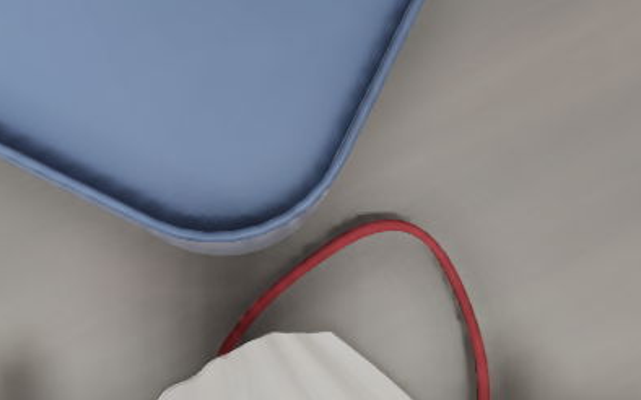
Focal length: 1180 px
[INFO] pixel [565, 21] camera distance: 23.3 centimetres
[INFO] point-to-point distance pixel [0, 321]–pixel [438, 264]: 8.5 centimetres
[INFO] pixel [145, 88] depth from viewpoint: 22.6 centimetres
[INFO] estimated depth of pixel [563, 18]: 23.3 centimetres
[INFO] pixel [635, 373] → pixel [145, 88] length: 10.9 centimetres
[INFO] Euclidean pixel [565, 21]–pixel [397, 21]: 3.3 centimetres
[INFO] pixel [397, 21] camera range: 22.8 centimetres
